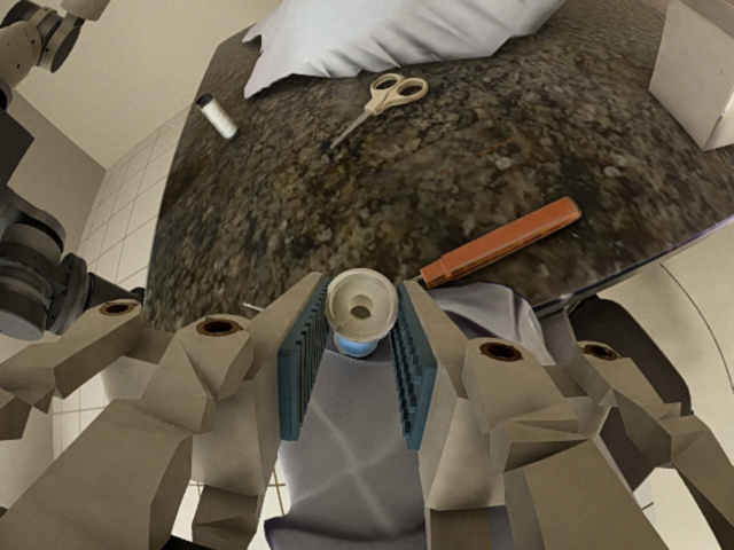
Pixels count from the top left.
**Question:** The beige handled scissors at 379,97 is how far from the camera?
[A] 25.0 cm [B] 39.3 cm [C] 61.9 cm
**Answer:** A

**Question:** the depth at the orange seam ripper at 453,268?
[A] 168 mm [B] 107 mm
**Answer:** A

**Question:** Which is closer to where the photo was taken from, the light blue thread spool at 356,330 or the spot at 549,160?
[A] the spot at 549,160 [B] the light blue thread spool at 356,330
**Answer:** B

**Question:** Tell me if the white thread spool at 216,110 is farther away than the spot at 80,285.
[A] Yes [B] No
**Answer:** B

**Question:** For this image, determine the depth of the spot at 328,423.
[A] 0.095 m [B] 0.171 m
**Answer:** A

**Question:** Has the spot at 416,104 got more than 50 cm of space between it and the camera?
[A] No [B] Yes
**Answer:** A

